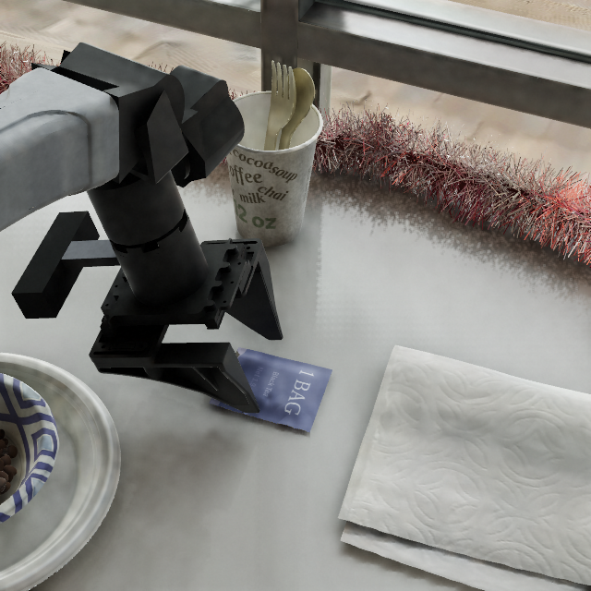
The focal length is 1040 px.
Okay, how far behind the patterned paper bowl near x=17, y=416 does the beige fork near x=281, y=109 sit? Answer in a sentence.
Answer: How much farther the beige fork near x=281, y=109 is than the patterned paper bowl near x=17, y=416 from the camera: 0.139 m.
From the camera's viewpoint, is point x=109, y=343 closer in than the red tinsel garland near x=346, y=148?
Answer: yes
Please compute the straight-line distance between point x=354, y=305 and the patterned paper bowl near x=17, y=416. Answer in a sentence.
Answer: The distance from point x=354, y=305 to the patterned paper bowl near x=17, y=416 is 0.291 m.
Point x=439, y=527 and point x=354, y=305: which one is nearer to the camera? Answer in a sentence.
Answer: Of point x=439, y=527 and point x=354, y=305, the one in front from the camera's view is point x=439, y=527.
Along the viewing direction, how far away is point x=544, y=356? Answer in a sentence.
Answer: Point x=544, y=356 lies at roughly 0.842 m from the camera.
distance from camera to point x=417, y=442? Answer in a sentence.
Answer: The estimated depth of point x=417, y=442 from the camera is 0.763 m.
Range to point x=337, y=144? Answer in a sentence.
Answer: The depth of point x=337, y=144 is 1.001 m.
